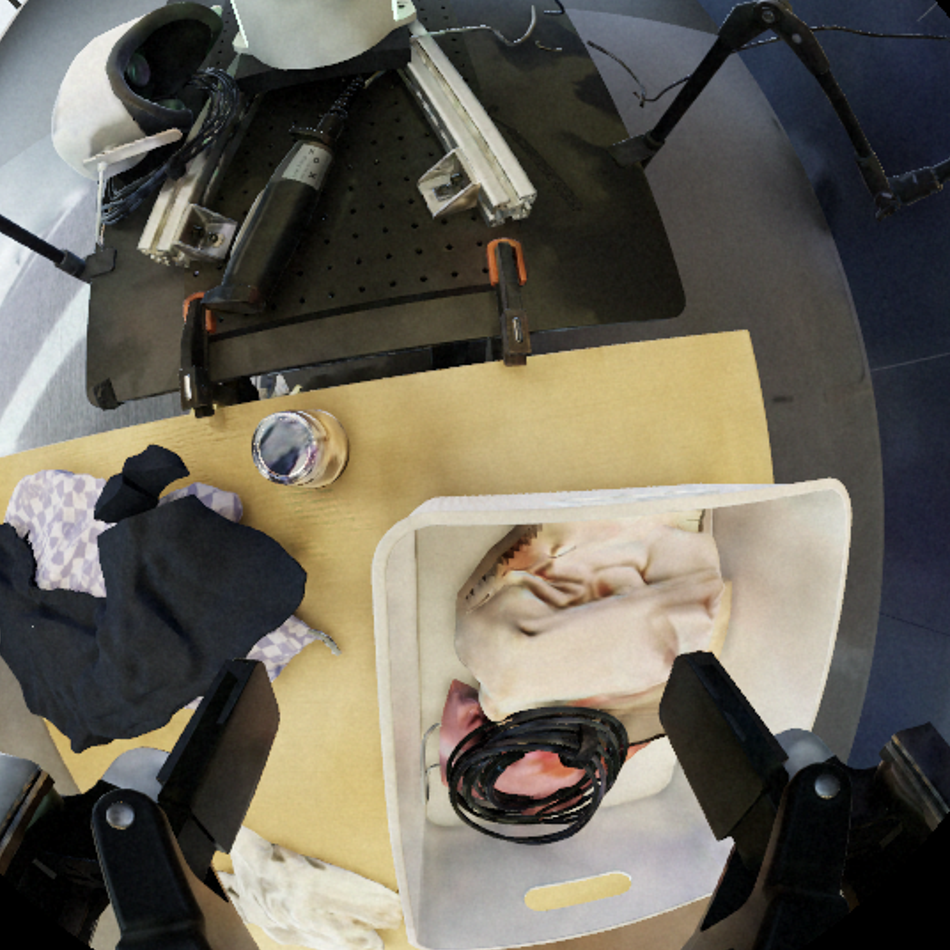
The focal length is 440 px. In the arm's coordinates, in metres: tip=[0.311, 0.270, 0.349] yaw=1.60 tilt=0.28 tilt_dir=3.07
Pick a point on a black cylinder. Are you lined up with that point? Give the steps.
Black cylinder: pixel (280, 224)
Where the gripper would land: (444, 510)
Gap right in the picture ≈ -0.132 m
Gap up in the picture ≈ 0.224 m
Picture right, in the arm's axes = (cos(yaw), sin(yaw)) = (cos(1.60), sin(1.60)) = (-0.029, 1.000)
Picture up, in the arm's axes = (-sin(yaw), cos(yaw)) = (-1.000, -0.029)
Move = gap right · picture right + gap up · picture up = -0.132 · (-0.029, 1.000) + 0.224 · (-1.000, -0.029) = (-0.220, -0.138) m
Target = tip + move = (0.311, 0.270) + (-0.220, -0.138) = (0.091, 0.132) m
Length of the move = √((-0.220)² + (-0.138)²) = 0.260 m
Lined up (within 0.02 m)? 0.260 ≥ 0.02, so no
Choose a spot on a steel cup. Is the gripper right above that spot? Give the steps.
Steel cup: pixel (316, 463)
Where the gripper would land: (444, 510)
Gap right in the picture ≈ -0.085 m
Gap up in the picture ≈ 0.038 m
Picture right, in the arm's axes = (cos(yaw), sin(yaw)) = (cos(1.60), sin(1.60)) = (-0.029, 1.000)
Picture up, in the arm's axes = (-sin(yaw), cos(yaw)) = (-1.000, -0.029)
Move = gap right · picture right + gap up · picture up = -0.085 · (-0.029, 1.000) + 0.038 · (-1.000, -0.029) = (-0.036, -0.086) m
Target = tip + move = (0.311, 0.270) + (-0.036, -0.086) = (0.275, 0.184) m
Length of the move = √((-0.036)² + (-0.086)²) = 0.093 m
Lined up (within 0.02 m)? 0.093 ≥ 0.02, so no
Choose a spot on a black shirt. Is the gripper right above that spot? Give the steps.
Black shirt: pixel (233, 580)
Where the gripper would land: (444, 510)
Gap right in the picture ≈ -0.152 m
Gap up in the picture ≈ -0.048 m
Picture right, in the arm's axes = (cos(yaw), sin(yaw)) = (cos(1.60), sin(1.60)) = (-0.029, 1.000)
Picture up, in the arm's axes = (-sin(yaw), cos(yaw)) = (-1.000, -0.029)
Move = gap right · picture right + gap up · picture up = -0.152 · (-0.029, 1.000) + (-0.048) · (-1.000, -0.029) = (0.052, -0.151) m
Target = tip + move = (0.311, 0.270) + (0.052, -0.151) = (0.363, 0.119) m
Length of the move = √(0.052² + (-0.151)²) = 0.160 m
Lined up (within 0.02 m)? 0.160 ≥ 0.02, so no
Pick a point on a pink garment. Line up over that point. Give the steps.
Pink garment: pixel (456, 725)
Where the gripper would land: (444, 510)
Gap right in the picture ≈ 0.009 m
Gap up in the picture ≈ -0.180 m
Picture right, in the arm's axes = (cos(yaw), sin(yaw)) = (cos(1.60), sin(1.60)) = (-0.029, 1.000)
Picture up, in the arm's axes = (-sin(yaw), cos(yaw)) = (-1.000, -0.029)
Move = gap right · picture right + gap up · picture up = 0.009 · (-0.029, 1.000) + (-0.180) · (-1.000, -0.029) = (0.180, 0.014) m
Target = tip + move = (0.311, 0.270) + (0.180, 0.014) = (0.491, 0.284) m
Length of the move = √(0.180² + 0.014²) = 0.181 m
Lined up to begin with (within 0.02 m)? 0.181 ≥ 0.02, so no
